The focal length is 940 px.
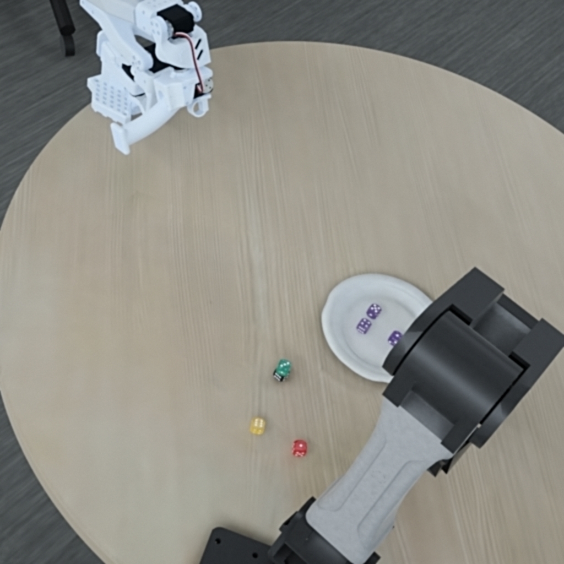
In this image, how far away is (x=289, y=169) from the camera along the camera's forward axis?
127.7 centimetres

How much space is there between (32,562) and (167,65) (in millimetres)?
921

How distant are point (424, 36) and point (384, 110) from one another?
1405 mm

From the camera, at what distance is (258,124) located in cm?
131.5

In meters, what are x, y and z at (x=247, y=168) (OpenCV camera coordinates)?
(-0.047, -0.153, 1.262)

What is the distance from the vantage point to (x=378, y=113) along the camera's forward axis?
54.21 inches

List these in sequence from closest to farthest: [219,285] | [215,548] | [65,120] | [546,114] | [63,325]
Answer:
[215,548], [63,325], [219,285], [65,120], [546,114]

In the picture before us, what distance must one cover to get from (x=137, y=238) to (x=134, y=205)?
52 millimetres

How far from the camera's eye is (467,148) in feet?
4.501

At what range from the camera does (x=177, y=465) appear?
0.996 meters

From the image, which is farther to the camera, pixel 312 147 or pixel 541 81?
pixel 541 81

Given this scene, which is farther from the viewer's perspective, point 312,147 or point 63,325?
point 312,147

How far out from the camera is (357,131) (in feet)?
4.418

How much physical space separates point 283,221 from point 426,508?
1.354 ft

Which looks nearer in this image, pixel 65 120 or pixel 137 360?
pixel 137 360

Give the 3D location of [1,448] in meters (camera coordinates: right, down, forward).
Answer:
(-0.518, 0.307, 1.731)

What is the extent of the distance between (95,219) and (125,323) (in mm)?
155

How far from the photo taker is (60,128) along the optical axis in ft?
7.254

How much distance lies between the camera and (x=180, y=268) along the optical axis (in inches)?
45.08

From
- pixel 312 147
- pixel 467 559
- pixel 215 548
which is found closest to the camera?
pixel 215 548

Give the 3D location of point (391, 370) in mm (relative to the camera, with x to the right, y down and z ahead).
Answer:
(78, 64, 669)

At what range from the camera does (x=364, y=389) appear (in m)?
1.097

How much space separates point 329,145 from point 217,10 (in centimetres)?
139.3
